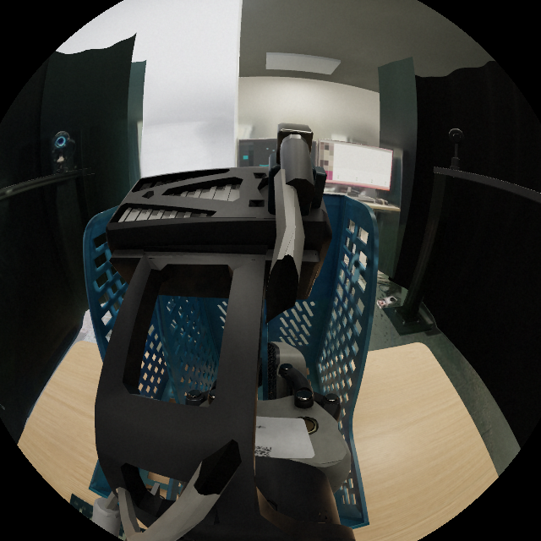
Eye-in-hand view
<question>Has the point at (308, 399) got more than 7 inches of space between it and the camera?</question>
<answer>nope</answer>
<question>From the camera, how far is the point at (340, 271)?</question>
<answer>Roughly 0.23 metres.</answer>
